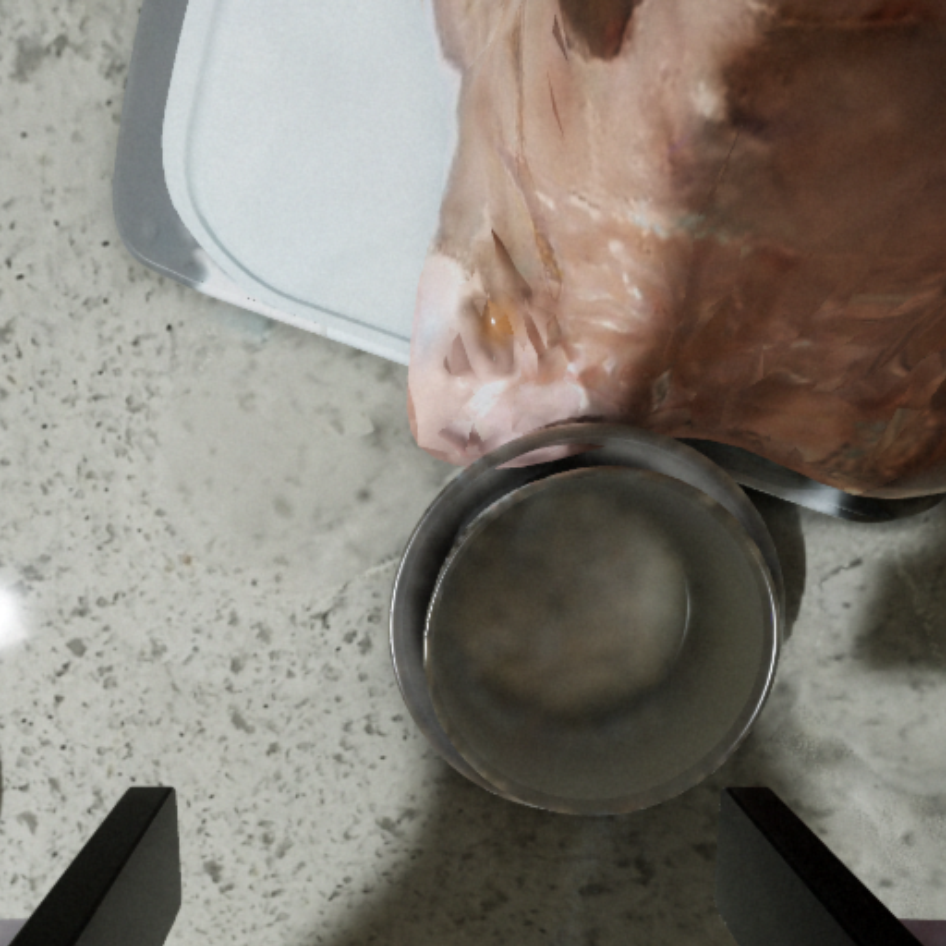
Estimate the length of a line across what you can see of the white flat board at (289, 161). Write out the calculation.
Actual size ≈ 10.4 cm
Edge pixels: (118, 133), (441, 187)
Apparent size = √((441 − 118)² + (187 − 133)²) = 327 px
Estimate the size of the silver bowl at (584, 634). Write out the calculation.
Actual size ≈ 11.2 cm
Edge pixels: (423, 640), (781, 640)
Apparent size = 781 − 423 = 358 px
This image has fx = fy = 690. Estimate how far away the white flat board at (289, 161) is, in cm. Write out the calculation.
Depth = focal length × actual size ÷ apparent size = 690 × 10.4 ÷ 327 = 21.9 cm
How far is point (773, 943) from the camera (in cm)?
9.3
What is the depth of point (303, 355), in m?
0.241
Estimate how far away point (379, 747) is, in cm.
26.2
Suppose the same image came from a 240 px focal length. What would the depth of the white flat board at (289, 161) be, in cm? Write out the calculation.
Depth = focal length × actual size ÷ apparent size = 240 × 10.4 ÷ 327 = 7.6 cm
